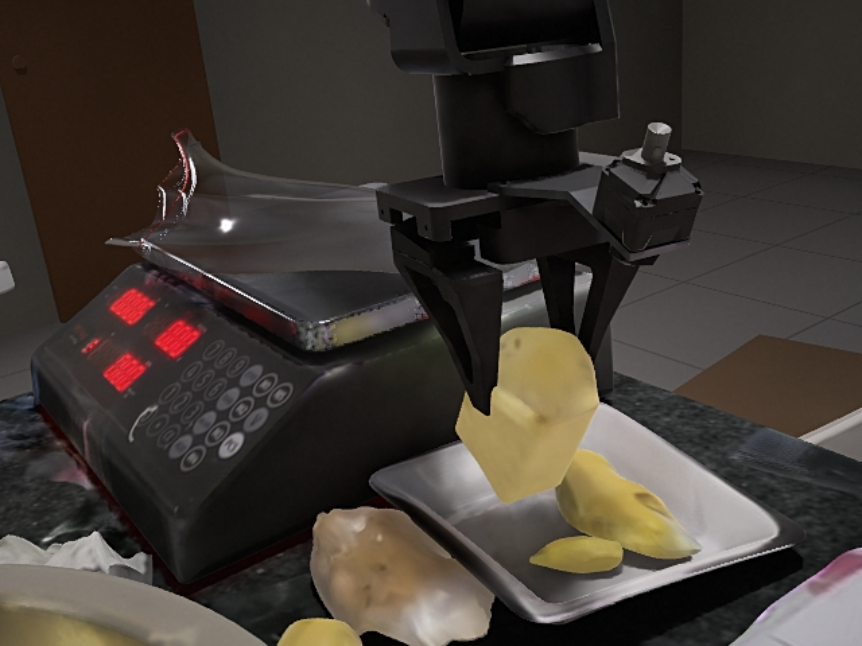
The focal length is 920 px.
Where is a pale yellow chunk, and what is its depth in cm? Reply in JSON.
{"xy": [556, 395], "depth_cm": 38.9}
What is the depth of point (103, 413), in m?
0.548
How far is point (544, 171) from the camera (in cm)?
35.9
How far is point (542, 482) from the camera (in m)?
0.413
